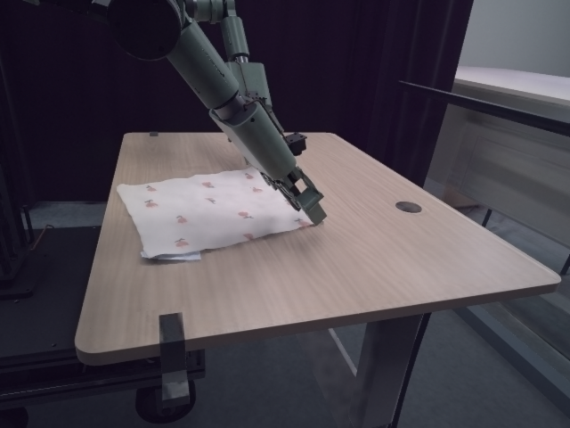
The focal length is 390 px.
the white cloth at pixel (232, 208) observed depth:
646 millimeters
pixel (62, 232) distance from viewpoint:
1159 millimeters
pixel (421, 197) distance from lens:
762 millimeters
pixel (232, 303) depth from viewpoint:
428 millimeters
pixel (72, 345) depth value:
766 millimeters
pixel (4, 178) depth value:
887 millimeters
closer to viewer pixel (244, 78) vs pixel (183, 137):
Pixel (244, 78)
